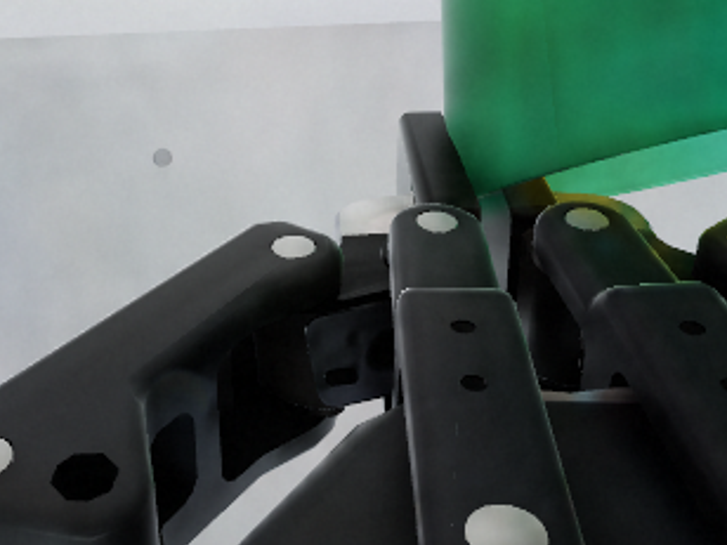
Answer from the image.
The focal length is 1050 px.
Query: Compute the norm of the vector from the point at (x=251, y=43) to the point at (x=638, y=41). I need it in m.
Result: About 0.332m.
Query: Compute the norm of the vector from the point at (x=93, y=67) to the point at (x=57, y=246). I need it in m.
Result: About 0.075m.
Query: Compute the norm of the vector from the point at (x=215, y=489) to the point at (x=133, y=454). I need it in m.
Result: About 0.029m.
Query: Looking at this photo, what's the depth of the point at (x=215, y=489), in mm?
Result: About 121mm.
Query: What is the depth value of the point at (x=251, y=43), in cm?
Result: About 44.7cm.
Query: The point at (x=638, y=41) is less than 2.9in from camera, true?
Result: No.
